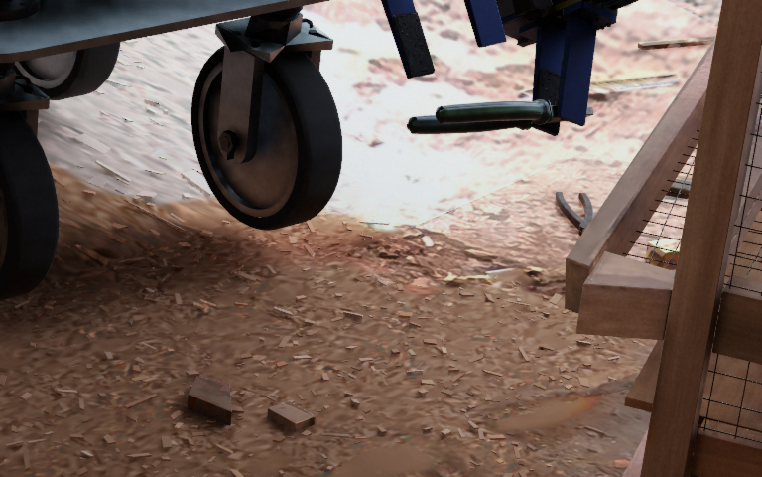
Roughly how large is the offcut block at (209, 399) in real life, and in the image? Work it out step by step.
True span ≈ 3.8 cm
Edges: (188, 394), (230, 405)
Apparent span = √((230 - 188)² + (405 - 394)²) = 43 px
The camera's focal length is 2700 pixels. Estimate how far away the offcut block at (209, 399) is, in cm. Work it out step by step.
Distance from the camera = focal length × true span / apparent span = 2700 × 3.8 / 43 = 238.6 cm
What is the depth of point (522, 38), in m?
2.292
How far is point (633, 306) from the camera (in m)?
1.590
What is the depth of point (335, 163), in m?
2.457
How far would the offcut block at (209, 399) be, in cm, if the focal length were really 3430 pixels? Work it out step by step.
Distance from the camera = focal length × true span / apparent span = 3430 × 3.8 / 43 = 303.1 cm
